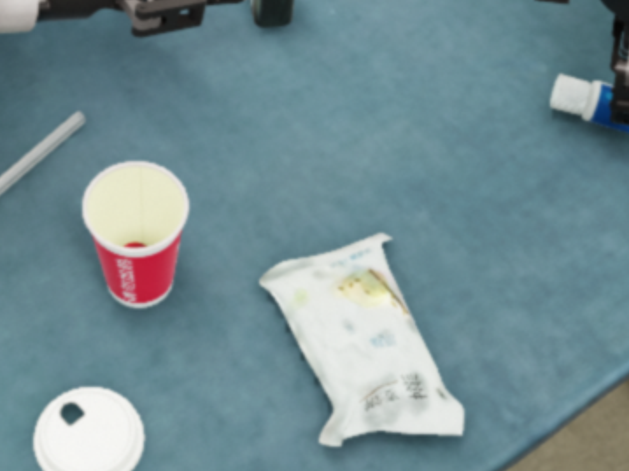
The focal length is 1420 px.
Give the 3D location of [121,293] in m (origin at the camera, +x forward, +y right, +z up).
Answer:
(1.070, -0.146, -0.044)

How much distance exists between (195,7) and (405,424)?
347 millimetres

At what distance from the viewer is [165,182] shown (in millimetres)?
1032

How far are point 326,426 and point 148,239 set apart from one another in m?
0.207

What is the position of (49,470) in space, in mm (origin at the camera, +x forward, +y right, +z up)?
(1014, -190, -169)

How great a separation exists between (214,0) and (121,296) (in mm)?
239

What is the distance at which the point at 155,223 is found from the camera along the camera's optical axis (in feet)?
3.548

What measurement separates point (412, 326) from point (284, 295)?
100 millimetres

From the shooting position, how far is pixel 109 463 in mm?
1011

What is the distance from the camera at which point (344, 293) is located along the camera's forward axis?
107.6cm

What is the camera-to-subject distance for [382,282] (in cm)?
108.5

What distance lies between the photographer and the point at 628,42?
1.064 meters

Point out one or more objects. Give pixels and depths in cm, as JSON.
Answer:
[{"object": "clear plastic strip", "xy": [34, 160], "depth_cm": 113.9}, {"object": "white snack bag", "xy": [344, 331], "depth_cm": 105.6}]

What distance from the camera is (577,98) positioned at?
1187mm

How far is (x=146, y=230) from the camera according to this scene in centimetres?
109.2
